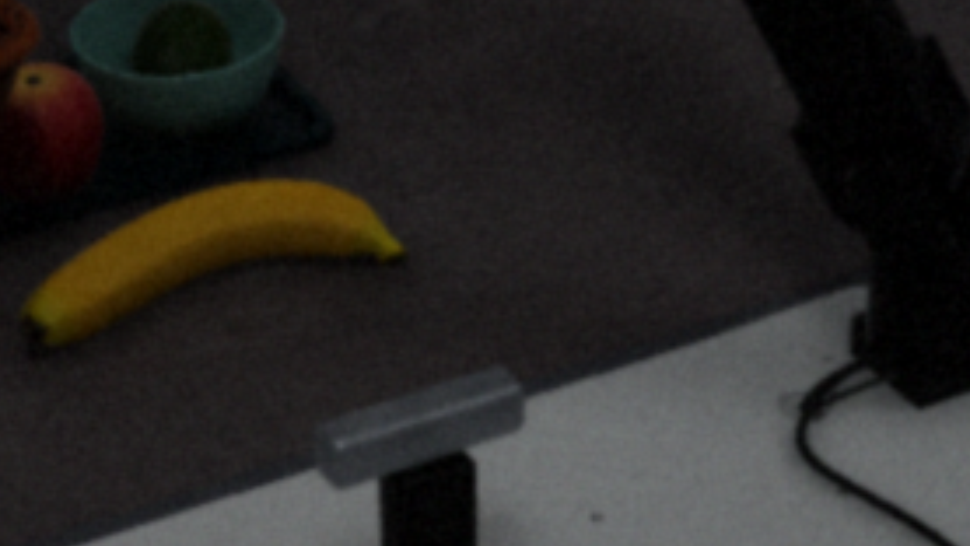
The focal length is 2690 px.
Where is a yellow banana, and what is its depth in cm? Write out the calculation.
Position in the image: (250, 222)
Endpoints: (35, 290), (374, 211)
Apparent size = √((374 − 35)² + (290 − 211)²) = 348 px
Real size ≈ 18.4 cm
Distance from the camera = focal length × real size ÷ apparent size = 2690 × 18.4 ÷ 348 = 142.2 cm
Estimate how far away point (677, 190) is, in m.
1.447
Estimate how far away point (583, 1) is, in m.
1.641
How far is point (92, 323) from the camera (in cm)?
133.9
